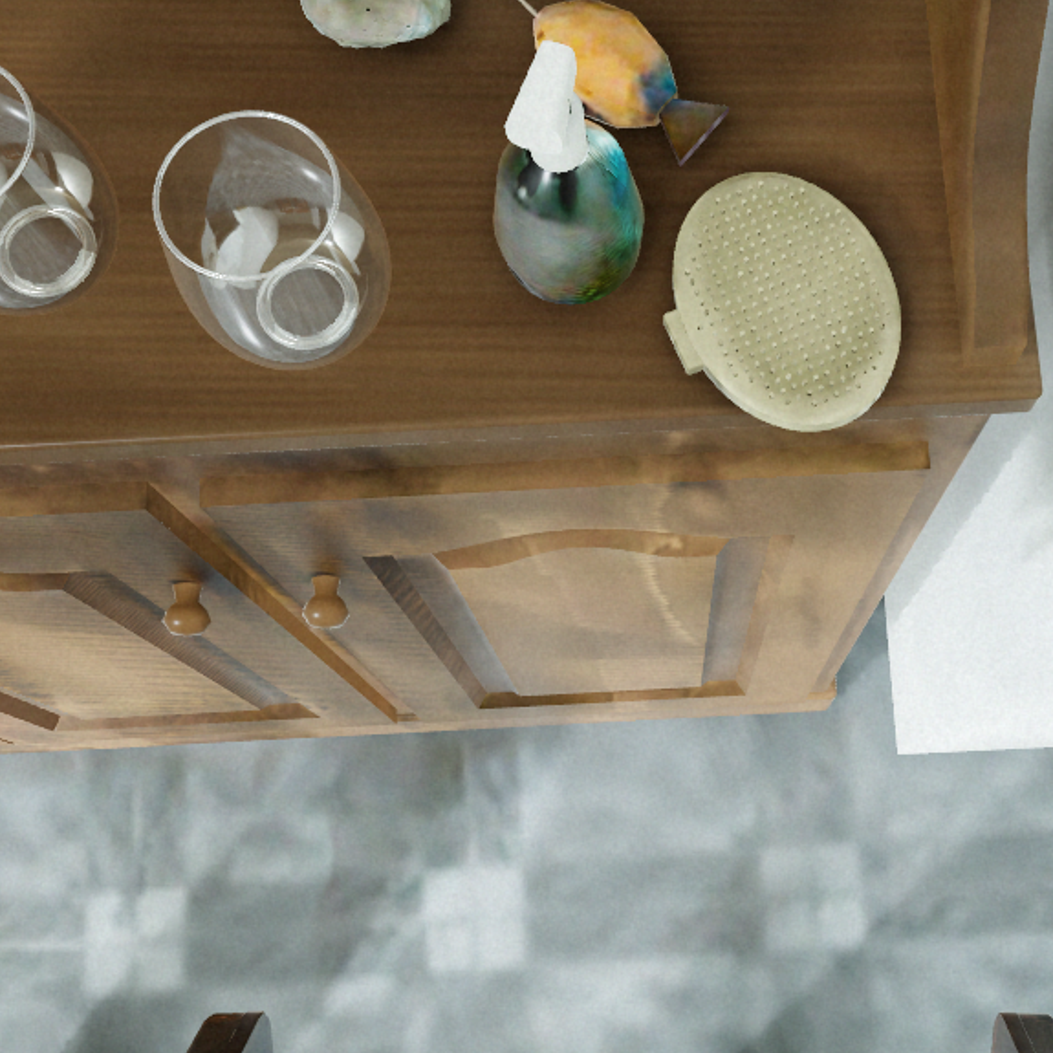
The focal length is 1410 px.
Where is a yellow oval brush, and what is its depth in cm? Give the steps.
Location: (803, 282)
Endpoints: (676, 246), (897, 357)
Apparent size = √((897 - 676)² + (357 - 246)²) = 247 px
True size ≈ 10.5 cm
Depth = focal length × true size / apparent size = 1410 × 10.5 / 247 = 59.9 cm
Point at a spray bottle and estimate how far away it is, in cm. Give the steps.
Location: (594, 242)
Endpoints: (496, 237), (638, 195)
Apparent size = √((638 - 496)² + (237 - 195)²) = 148 px
True size ≈ 6.2 cm
Depth = focal length × true size / apparent size = 1410 × 6.2 / 148 = 59.1 cm
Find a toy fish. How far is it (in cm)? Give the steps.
Location: (610, 75)
Endpoints: (549, 5), (695, 149)
Apparent size = √((695 - 549)² + (149 - 5)²) = 205 px
True size ≈ 9.1 cm
Depth = focal length × true size / apparent size = 1410 × 9.1 / 205 = 62.6 cm
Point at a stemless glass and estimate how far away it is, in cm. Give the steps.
Location: (319, 262)
Endpoints: (177, 287), (366, 193)
Apparent size = √((366 - 177)² + (287 - 193)²) = 211 px
True size ≈ 8.0 cm
Depth = focal length × true size / apparent size = 1410 × 8.0 / 211 = 53.5 cm
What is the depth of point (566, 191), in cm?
54.7
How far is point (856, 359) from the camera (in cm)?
59.2
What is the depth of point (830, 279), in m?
0.600
